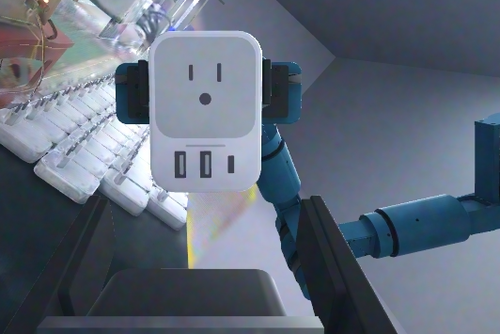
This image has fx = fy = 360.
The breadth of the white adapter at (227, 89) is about 5.8 cm.
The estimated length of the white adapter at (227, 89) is 8.4 cm.
